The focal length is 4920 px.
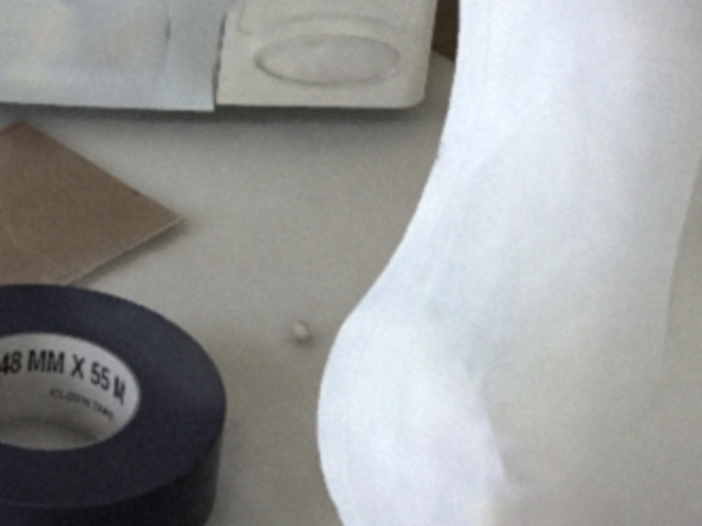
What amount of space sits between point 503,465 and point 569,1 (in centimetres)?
13.4

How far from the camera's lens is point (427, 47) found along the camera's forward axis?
2312 mm

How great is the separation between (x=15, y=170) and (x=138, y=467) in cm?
28.2

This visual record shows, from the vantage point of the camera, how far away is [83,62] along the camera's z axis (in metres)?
2.290

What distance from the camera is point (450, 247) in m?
1.405

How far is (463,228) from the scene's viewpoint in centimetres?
140.6

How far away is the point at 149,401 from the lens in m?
2.070

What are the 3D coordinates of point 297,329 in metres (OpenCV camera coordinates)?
(-0.024, 0.030, 2.193)

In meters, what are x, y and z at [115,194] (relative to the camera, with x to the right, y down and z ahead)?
(-0.109, -0.032, 2.268)

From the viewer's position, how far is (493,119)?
4.636 feet

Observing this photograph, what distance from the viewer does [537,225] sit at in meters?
1.394

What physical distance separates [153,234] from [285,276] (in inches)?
2.50

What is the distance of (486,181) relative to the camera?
1.408 m

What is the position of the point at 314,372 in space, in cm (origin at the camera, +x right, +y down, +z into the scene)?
(-1.6, 4.8, 217.9)

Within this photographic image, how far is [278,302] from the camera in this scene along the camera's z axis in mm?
2219
